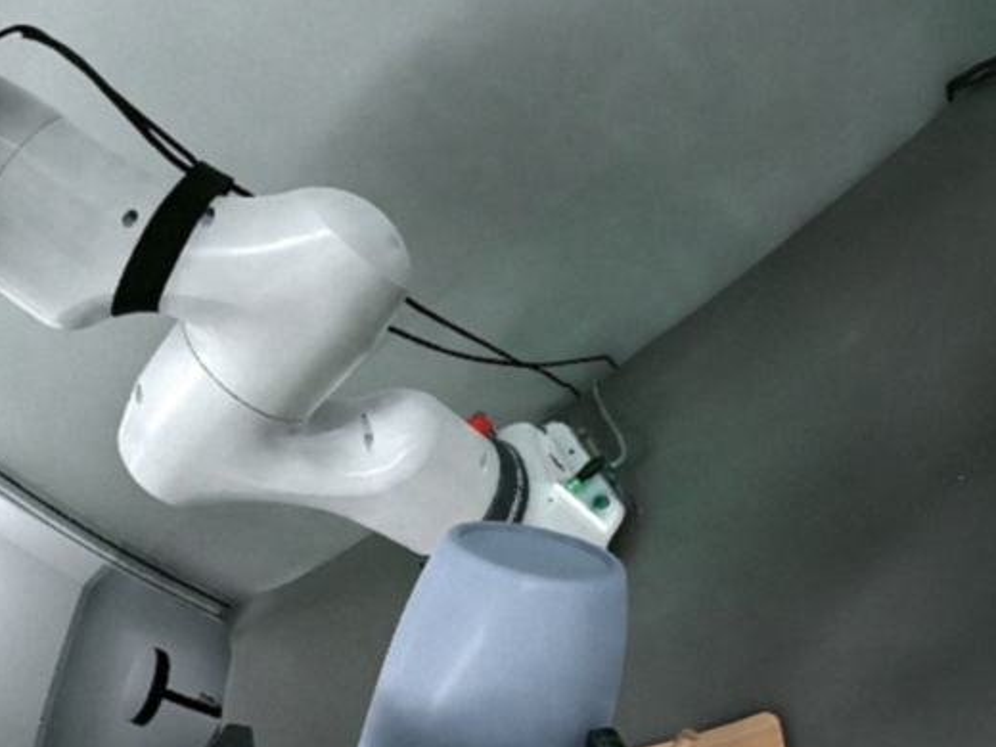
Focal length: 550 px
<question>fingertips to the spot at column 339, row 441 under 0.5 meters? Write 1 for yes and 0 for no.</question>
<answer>1</answer>
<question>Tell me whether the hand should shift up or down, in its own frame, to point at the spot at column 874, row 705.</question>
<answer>The gripper should go down.</answer>
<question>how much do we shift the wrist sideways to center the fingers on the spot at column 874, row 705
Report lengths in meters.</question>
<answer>About 0.301 meters right, I think.</answer>
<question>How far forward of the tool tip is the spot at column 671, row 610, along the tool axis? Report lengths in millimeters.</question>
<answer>Approx. 274 millimeters.</answer>
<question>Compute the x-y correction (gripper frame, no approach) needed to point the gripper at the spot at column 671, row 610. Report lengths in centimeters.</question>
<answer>Move 20.9 centimeters right and 6.8 centimeters down.</answer>
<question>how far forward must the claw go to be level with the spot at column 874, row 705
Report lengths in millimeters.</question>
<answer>Estimated 110 millimeters.</answer>
